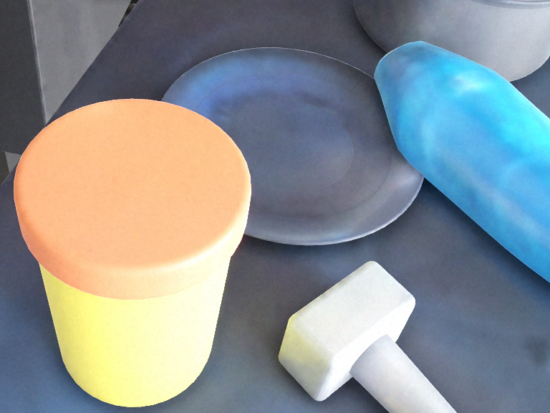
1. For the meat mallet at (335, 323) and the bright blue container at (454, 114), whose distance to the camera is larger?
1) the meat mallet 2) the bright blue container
2
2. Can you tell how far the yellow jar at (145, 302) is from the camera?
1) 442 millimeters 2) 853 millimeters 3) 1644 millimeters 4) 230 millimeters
4
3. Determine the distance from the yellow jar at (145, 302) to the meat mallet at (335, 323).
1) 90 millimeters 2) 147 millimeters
1
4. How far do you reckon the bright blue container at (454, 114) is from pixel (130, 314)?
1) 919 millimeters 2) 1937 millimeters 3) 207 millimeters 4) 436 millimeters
3
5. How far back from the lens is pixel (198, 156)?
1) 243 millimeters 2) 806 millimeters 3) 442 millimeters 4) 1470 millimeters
1
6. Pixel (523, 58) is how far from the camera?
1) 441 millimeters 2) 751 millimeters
1
